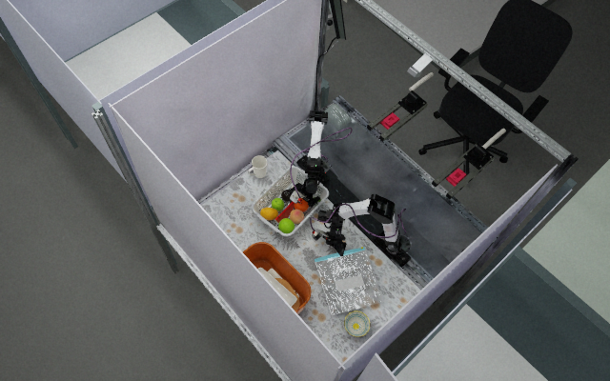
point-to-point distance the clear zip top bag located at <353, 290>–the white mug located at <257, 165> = 0.85 m.
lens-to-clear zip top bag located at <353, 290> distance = 2.61 m.
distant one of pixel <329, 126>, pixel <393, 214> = Pixel <329, 126>.
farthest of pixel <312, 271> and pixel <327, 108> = Pixel <327, 108>.
